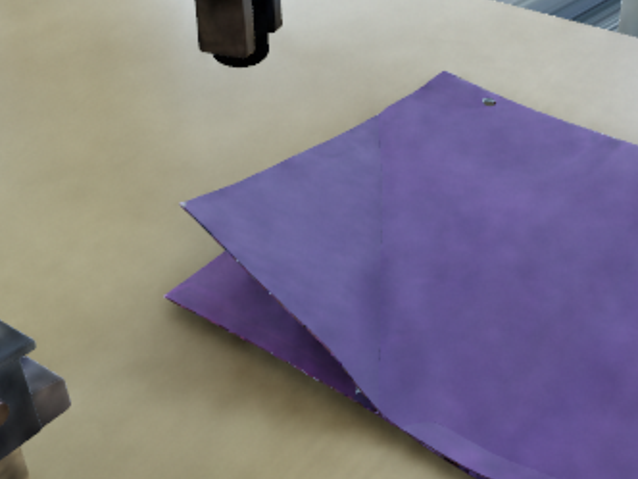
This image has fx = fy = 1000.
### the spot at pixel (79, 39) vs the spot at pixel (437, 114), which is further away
spot at pixel (79, 39)

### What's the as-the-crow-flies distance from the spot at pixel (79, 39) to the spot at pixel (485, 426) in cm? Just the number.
40.8

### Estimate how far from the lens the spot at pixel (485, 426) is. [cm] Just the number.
38.6

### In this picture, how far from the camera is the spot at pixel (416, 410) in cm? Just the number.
39.1

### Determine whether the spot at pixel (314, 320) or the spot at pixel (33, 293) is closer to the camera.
spot at pixel (314, 320)

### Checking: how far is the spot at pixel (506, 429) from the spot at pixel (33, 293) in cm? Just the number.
22.0

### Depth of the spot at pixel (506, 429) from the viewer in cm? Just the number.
38.4

